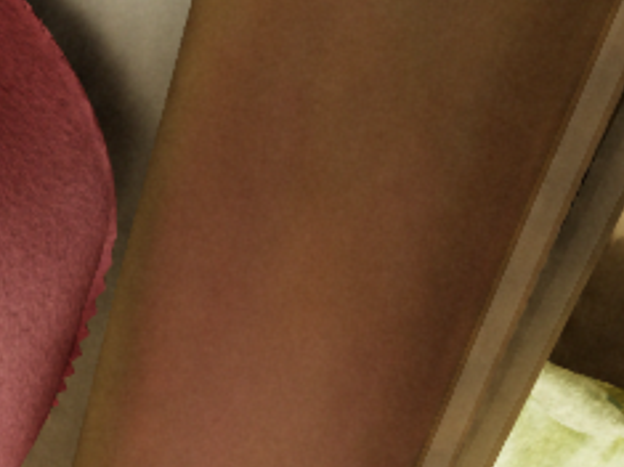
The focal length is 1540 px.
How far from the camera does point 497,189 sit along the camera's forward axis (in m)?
0.122

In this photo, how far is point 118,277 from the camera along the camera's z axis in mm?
446

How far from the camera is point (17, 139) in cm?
36.6

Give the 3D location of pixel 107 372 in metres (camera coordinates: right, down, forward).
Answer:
(-0.057, 0.039, 0.431)

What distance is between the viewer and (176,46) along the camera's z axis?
403 mm

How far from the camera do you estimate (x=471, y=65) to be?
0.136 meters

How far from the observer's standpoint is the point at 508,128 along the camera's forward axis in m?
0.123

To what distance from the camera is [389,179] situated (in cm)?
15.8

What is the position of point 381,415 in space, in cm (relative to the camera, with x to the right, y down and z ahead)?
(0.7, 1.7, 14.4)

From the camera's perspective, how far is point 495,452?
0.455 ft

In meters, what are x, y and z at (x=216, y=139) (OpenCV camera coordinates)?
(-0.019, -0.019, 0.315)

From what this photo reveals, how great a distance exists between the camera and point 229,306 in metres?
0.256
